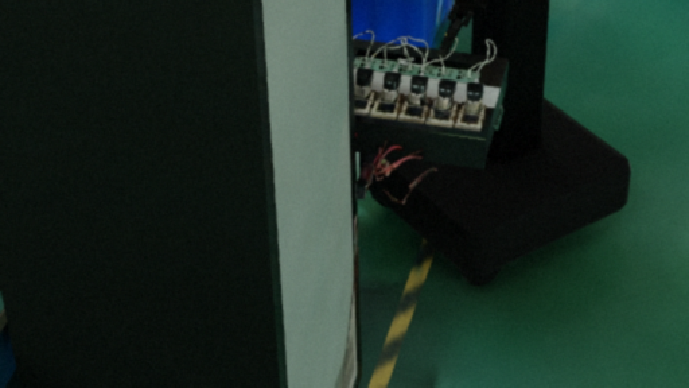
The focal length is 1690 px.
Estimate the camera's range to the surface at (588, 191). (in centimeters)

479

the depth at the surface at (482, 45)? (in centimeters)

468

Is the surface at (424, 194) nearer the camera than the surface at (425, 37), or is it the reverse?

surface at (424, 194)

Which is closest to the camera between the surface at (571, 121) and the surface at (475, 105)?

surface at (475, 105)

Camera-to-surface at (524, 185) range? (in centimeters)

477

What's the length of the vector from the surface at (482, 45) to the surface at (588, 191)? (in centimeters)

52

